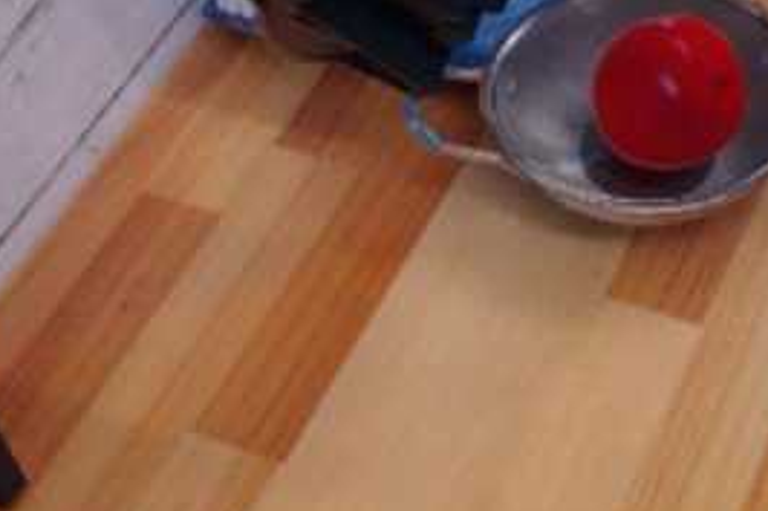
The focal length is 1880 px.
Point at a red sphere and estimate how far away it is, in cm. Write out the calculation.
Location: (691, 102)
Endpoints: (668, 15), (668, 170)
Span in the image = 170 - 15 = 155 px
Physical span ≈ 4.5 cm
Depth = focal length · physical span / span in the image = 1880 · 4.5 / 155 = 54.6 cm
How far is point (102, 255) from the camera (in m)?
0.56
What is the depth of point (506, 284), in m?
0.54
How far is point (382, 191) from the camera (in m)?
0.57
